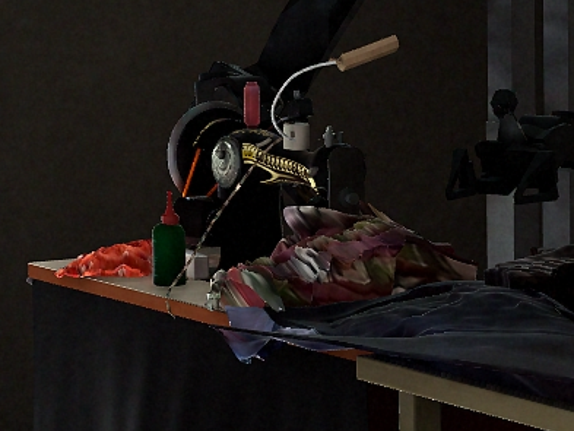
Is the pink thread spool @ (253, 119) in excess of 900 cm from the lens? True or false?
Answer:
false
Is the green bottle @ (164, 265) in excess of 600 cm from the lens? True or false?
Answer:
false
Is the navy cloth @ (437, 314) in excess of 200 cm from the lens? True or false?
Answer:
true
